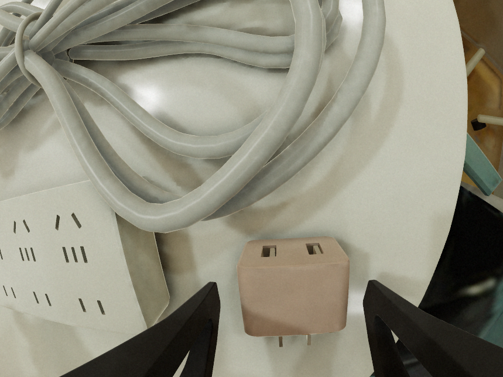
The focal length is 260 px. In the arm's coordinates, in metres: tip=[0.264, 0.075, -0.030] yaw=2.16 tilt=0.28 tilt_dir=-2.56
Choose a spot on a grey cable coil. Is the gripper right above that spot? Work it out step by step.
Grey cable coil: pixel (61, 40)
Going straight down, the gripper lands at: (291, 275)
Gap right in the image ~ -0.107 m
Gap up in the image ~ 0.116 m
Image right, in the arm's axes = (cos(yaw), sin(yaw)) = (cos(2.16), sin(2.16)) = (-0.556, 0.831)
Image up, in the arm's axes = (-sin(yaw), cos(yaw)) = (-0.831, -0.556)
Move = gap right * image right + gap up * image up = -0.107 * (-0.556, 0.831) + 0.116 * (-0.831, -0.556) = (-0.037, -0.153) m
Target = tip + move = (0.264, 0.075) + (-0.037, -0.153) = (0.227, -0.078) m
Length of the move = sqrt((-0.037)**2 + (-0.153)**2) = 0.157 m
Lined up (within 0.02 m)? 0.157 >= 0.02, so no
